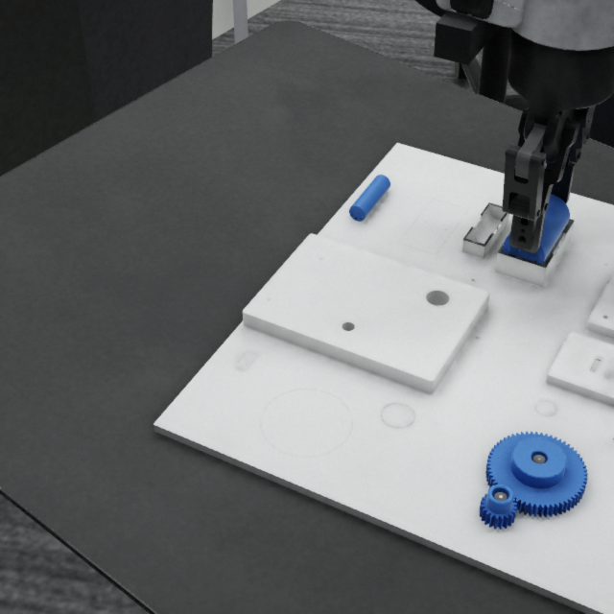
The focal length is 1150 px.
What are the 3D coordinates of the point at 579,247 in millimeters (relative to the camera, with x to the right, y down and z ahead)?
(215, -47, 907)

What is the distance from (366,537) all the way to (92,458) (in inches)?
7.43

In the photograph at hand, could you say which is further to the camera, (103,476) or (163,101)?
(163,101)

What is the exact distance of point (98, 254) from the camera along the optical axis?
35.97 inches

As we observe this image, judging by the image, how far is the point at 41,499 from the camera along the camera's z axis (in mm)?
729

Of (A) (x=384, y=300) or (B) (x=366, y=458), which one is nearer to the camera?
(B) (x=366, y=458)

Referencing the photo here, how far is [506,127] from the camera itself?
3.449 feet

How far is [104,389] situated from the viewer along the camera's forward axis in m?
0.80

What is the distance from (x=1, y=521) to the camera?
164.6 cm

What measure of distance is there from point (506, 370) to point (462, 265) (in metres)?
0.12

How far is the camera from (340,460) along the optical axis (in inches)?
29.28

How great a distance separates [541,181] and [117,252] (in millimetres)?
340

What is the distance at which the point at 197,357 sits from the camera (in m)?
0.82

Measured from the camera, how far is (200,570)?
0.69 meters

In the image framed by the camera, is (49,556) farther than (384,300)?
Yes

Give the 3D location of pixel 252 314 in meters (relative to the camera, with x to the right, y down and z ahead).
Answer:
(-0.039, 0.005, 0.829)

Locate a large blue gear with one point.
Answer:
[559, 491]

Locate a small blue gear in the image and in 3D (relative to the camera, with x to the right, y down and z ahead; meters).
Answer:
(497,512), at (0.115, 0.125, 0.696)

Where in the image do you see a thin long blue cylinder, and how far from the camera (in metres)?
[382, 186], 0.948 metres

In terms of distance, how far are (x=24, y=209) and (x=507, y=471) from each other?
0.47m
